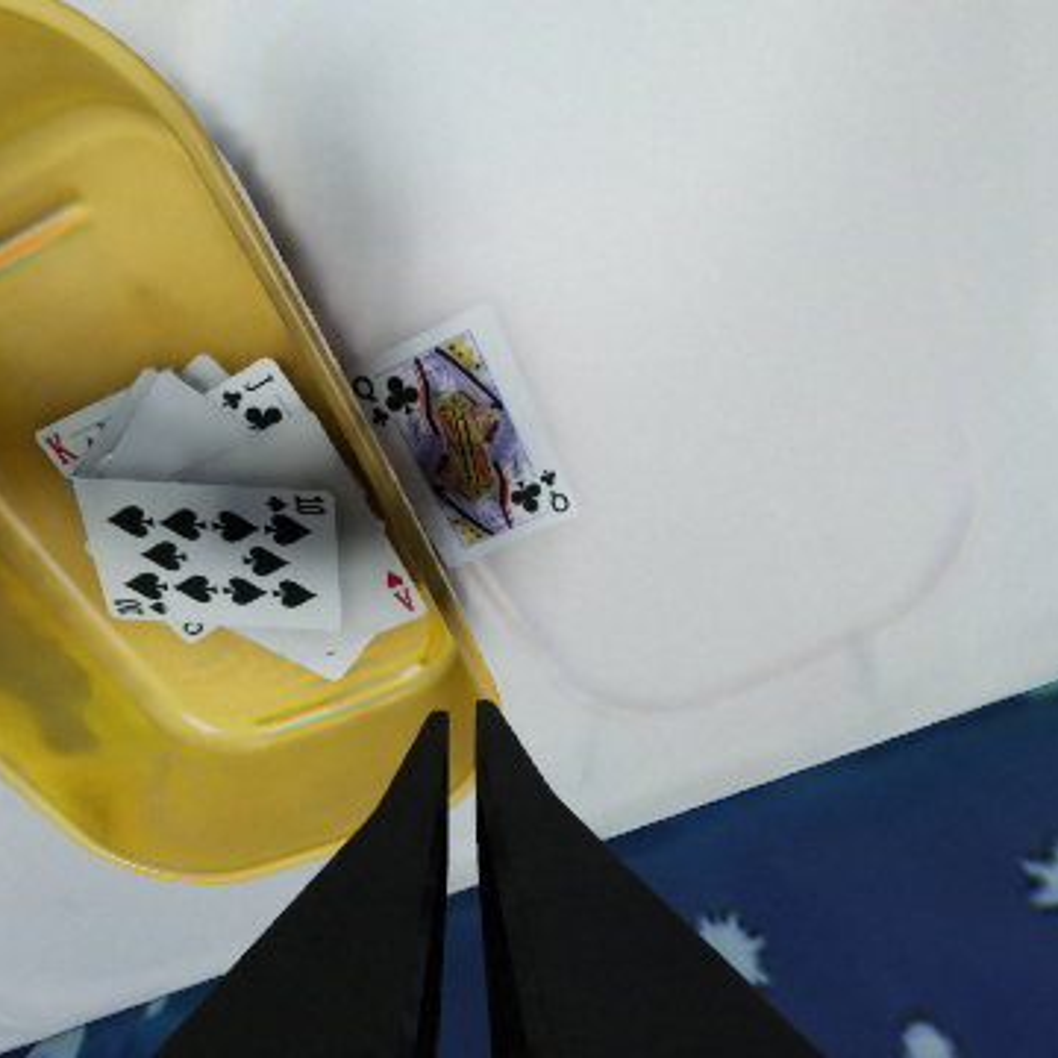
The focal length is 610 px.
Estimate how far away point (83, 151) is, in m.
0.176
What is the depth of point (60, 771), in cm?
21.9
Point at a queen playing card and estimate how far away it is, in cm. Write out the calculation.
Location: (468, 468)
Endpoints: (415, 338), (517, 540)
Apparent span = sqrt((517 - 415)^2 + (540 - 338)^2) = 226 px
True span ≈ 8.5 cm
Depth = focal length * true span / apparent span = 610 * 8.5 / 226 = 22.9 cm
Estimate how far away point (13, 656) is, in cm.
21.7
